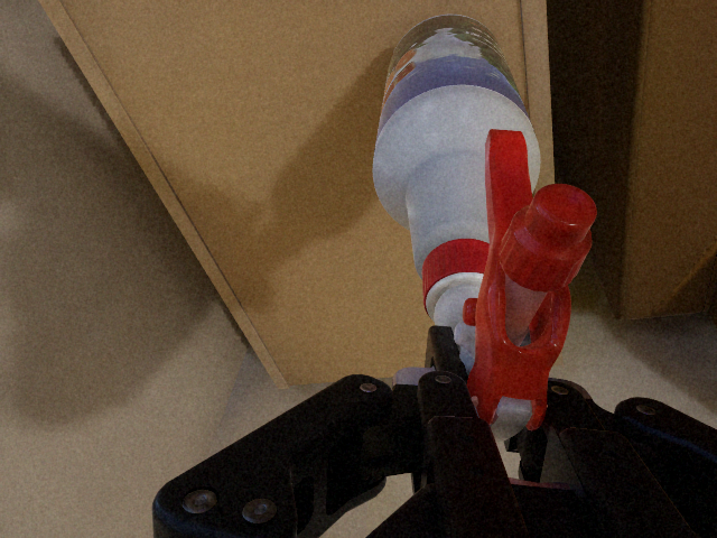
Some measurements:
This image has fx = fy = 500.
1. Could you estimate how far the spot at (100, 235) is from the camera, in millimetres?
Along the camera's viewing axis, the spot at (100, 235) is 582 mm out.
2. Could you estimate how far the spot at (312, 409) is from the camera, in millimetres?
Along the camera's viewing axis, the spot at (312, 409) is 106 mm out.
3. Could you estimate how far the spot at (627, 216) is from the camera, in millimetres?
Along the camera's viewing axis, the spot at (627, 216) is 532 mm out.
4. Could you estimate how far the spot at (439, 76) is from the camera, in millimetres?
Along the camera's viewing axis, the spot at (439, 76) is 249 mm out.
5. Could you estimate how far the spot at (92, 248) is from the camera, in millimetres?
Along the camera's viewing axis, the spot at (92, 248) is 568 mm out.
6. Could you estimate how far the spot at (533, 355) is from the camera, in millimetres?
Along the camera's viewing axis, the spot at (533, 355) is 103 mm out.
